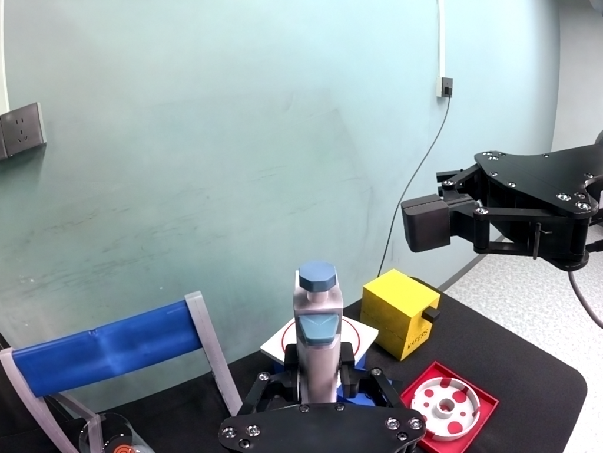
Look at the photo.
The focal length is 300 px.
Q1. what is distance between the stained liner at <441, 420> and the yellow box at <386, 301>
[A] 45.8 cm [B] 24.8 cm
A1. [B]

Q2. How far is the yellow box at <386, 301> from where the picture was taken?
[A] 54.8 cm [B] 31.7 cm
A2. [A]

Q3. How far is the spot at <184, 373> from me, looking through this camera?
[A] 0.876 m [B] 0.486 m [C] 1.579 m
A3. [A]

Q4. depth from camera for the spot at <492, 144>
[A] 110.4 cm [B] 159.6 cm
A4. [B]

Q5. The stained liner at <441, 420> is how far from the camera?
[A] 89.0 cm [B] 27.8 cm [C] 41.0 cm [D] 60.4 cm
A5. [C]

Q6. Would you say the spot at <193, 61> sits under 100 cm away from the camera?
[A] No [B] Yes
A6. [B]

